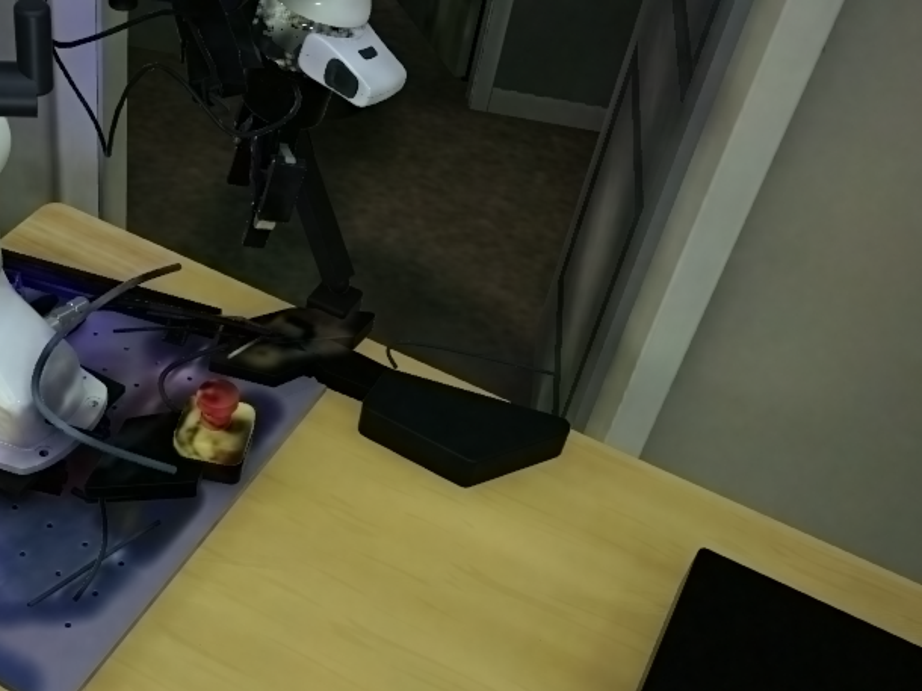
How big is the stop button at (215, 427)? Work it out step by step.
True span ≈ 9.2 cm
Edge pixels: (202, 469), (231, 382)
Span in the image = sqrt((231 - 202)^2 + (469 - 382)^2) = 92 px
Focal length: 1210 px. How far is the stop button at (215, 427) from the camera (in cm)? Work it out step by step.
Distance = focal length * true span / span in the image = 1210 * 9.2 / 92 = 121.0 cm
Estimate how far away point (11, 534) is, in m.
1.12
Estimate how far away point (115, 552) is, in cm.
112.5
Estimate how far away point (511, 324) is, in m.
2.89
